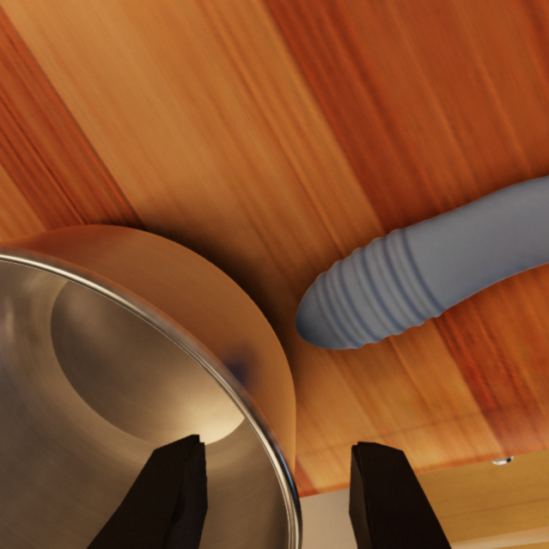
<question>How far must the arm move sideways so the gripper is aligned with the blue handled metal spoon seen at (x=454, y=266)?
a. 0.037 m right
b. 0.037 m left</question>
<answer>a</answer>
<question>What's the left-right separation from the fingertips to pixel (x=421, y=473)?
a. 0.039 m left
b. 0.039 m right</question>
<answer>b</answer>
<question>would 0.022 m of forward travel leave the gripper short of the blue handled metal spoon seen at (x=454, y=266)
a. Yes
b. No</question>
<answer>b</answer>
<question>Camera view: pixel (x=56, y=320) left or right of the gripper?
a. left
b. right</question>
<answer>a</answer>
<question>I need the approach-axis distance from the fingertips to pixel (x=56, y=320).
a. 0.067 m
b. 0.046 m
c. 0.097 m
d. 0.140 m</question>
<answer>b</answer>
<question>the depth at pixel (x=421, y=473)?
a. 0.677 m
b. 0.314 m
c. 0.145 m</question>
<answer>c</answer>
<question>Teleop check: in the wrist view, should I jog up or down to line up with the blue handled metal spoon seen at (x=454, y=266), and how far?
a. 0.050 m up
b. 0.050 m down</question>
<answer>a</answer>
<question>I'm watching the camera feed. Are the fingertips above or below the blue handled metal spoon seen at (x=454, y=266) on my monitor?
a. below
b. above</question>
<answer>a</answer>
